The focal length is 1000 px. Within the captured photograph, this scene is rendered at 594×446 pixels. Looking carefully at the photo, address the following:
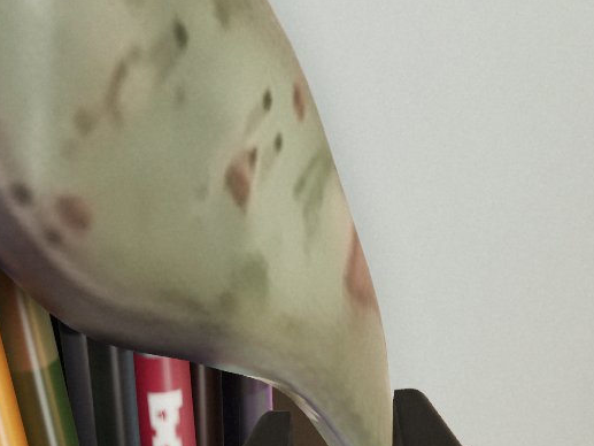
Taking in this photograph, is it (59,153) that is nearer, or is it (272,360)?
(59,153)

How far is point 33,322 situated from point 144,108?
1.91 inches

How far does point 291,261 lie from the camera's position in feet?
0.523

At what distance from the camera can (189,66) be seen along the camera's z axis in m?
0.135

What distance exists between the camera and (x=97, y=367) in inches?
6.48

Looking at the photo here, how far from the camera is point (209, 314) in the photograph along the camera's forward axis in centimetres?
14.7

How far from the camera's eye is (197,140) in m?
0.140

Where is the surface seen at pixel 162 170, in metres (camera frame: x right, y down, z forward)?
(-0.018, -0.007, 0.136)

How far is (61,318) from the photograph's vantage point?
0.442 ft

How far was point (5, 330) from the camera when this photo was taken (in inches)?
6.30

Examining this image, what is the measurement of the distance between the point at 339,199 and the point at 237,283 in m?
0.034

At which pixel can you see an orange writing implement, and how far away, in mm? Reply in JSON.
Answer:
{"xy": [1, 410], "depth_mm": 161}

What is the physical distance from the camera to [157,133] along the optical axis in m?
0.133

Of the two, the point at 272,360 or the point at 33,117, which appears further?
the point at 272,360

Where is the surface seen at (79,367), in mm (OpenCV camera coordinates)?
(-36, 24, 168)

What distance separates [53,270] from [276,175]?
42 mm
